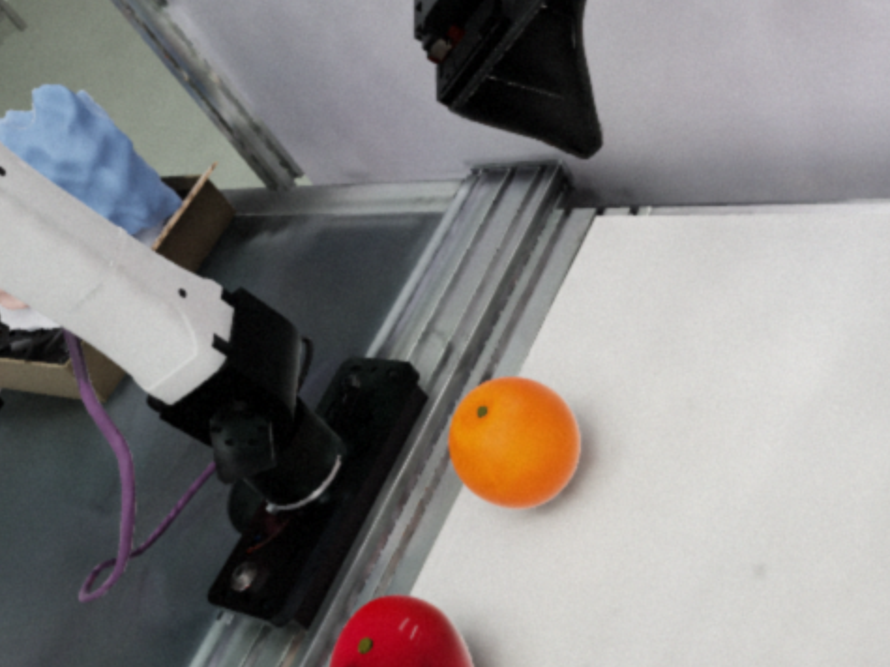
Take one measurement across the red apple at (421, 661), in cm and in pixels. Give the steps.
Physical span ≈ 7.4 cm
Edge pixels: (330, 661), (472, 661)
Span in pixels = 472 - 330 = 142 px
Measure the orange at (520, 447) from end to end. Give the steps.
Physical span ≈ 7.8 cm
Edge pixels: (467, 395), (562, 489)
Span in pixels = sqrt((562 - 467)^2 + (489 - 395)^2) = 134 px
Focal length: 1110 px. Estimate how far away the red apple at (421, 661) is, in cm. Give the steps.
Distance from the camera = focal length * physical span / span in pixels = 1110 * 7.4 / 142 = 57.8 cm
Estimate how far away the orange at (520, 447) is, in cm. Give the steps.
Distance from the camera = focal length * physical span / span in pixels = 1110 * 7.8 / 134 = 64.6 cm
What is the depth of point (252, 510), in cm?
85.4
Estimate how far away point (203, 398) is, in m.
0.647
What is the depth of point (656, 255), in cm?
77.3
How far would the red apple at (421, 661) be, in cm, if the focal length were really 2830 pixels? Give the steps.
Distance from the camera = focal length * physical span / span in pixels = 2830 * 7.4 / 142 = 147.5 cm
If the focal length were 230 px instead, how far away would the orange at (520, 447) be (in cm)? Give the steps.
Distance from the camera = focal length * physical span / span in pixels = 230 * 7.8 / 134 = 13.4 cm
